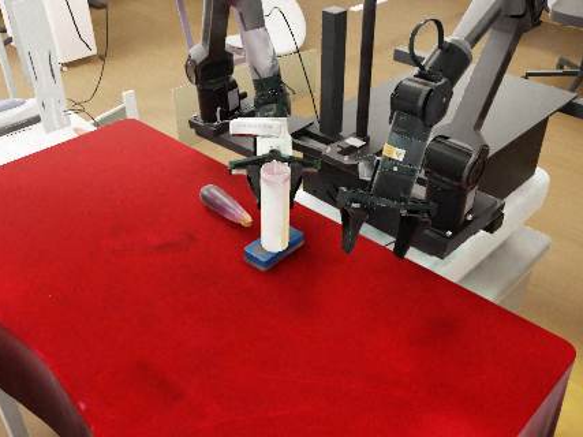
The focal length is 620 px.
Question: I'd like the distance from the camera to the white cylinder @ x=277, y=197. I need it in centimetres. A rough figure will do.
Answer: About 104cm from the camera.

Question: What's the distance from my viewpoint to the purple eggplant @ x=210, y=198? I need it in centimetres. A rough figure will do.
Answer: I'd estimate 124cm.

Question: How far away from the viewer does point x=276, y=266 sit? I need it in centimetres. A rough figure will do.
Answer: Point x=276, y=266 sits about 112cm away.

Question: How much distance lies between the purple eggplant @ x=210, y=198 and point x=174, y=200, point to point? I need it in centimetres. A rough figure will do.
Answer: Close to 10cm.

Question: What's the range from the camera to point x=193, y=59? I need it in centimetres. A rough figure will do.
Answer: Somewhere near 132cm.

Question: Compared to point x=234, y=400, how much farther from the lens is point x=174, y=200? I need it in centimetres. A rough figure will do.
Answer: It's 42cm farther away.

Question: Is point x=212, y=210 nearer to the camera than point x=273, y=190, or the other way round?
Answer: Point x=273, y=190 is the nearer one.

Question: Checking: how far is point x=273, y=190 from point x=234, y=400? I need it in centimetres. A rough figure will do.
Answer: Roughly 34cm in a straight line.

